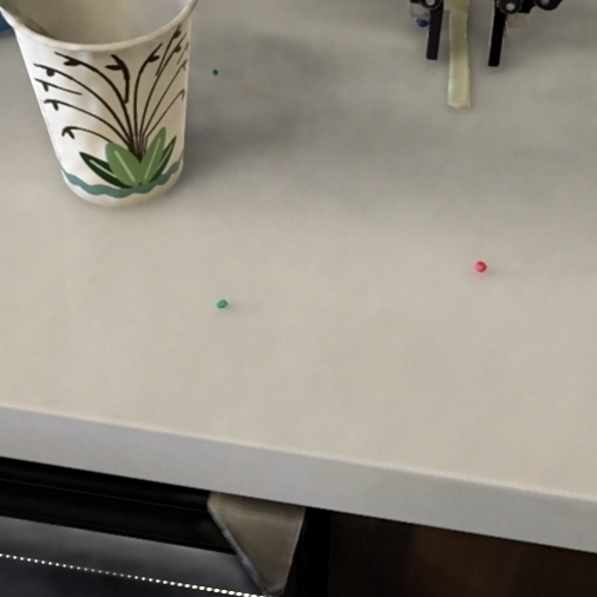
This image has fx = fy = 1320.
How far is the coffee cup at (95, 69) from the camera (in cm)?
60.0
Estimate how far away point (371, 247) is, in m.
0.639
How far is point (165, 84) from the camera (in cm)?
59.5
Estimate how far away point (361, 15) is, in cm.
76.3
